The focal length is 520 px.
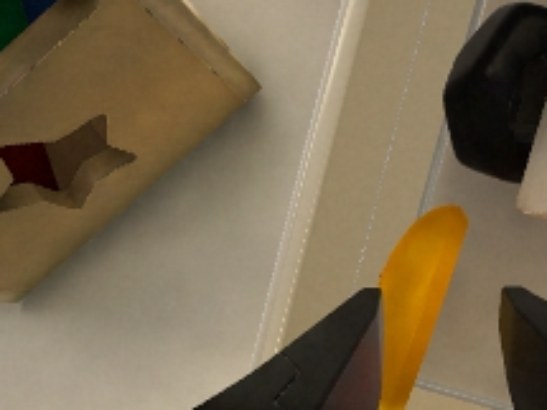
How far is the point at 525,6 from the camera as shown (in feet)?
0.505

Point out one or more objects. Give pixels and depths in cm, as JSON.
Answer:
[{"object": "orange-yellow toy", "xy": [441, 230], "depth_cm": 14.2}]

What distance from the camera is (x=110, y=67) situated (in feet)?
0.615

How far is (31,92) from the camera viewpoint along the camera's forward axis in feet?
0.589

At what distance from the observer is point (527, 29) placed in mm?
151

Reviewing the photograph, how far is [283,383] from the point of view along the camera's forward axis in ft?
0.216

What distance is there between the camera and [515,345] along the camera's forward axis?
3.28 inches
